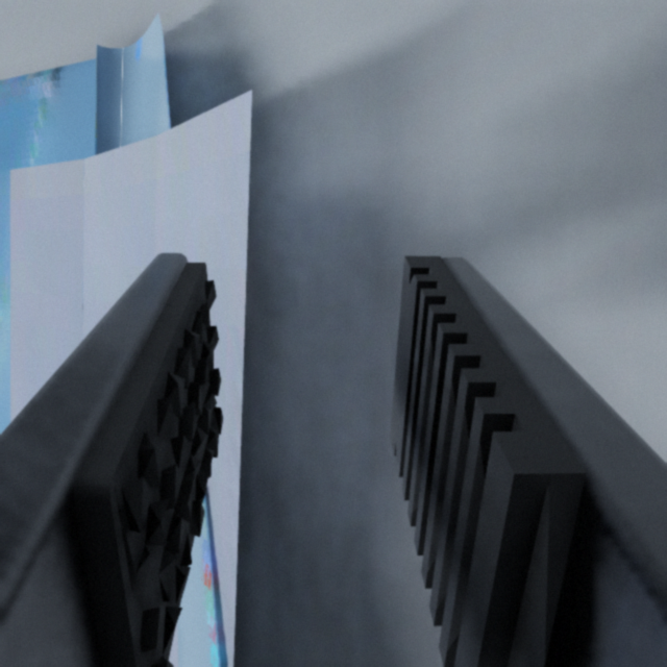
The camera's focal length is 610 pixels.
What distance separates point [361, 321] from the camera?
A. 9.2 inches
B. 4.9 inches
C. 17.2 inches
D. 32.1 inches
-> B. 4.9 inches
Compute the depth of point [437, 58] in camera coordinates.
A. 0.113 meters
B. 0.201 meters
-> A. 0.113 meters
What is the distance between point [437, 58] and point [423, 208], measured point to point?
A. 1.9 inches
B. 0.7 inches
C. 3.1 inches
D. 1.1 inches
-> D. 1.1 inches
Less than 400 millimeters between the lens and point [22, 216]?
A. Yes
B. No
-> A. Yes
